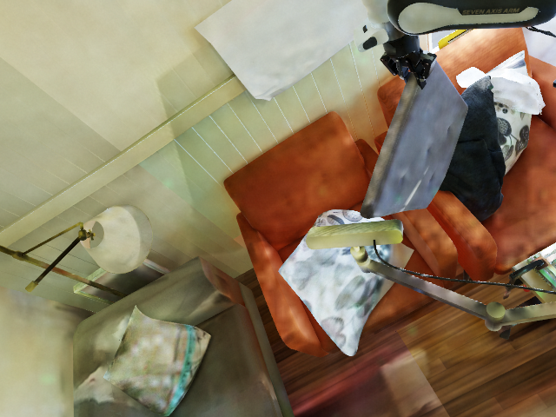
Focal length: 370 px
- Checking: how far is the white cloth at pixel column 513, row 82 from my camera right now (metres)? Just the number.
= 1.35
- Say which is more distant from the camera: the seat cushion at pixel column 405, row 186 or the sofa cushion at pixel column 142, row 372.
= sofa cushion
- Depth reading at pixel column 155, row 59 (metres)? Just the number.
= 1.13
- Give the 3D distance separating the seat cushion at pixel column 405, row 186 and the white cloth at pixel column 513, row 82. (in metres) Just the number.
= 0.71
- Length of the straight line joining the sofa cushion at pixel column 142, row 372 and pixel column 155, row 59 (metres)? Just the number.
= 1.26
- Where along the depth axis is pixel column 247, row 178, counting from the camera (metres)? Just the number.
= 1.60
